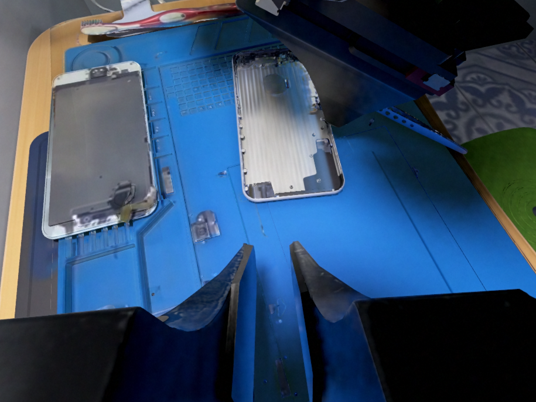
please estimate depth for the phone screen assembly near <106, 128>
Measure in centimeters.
23.9 centimeters

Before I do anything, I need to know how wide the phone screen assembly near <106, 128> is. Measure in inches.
3.0 inches

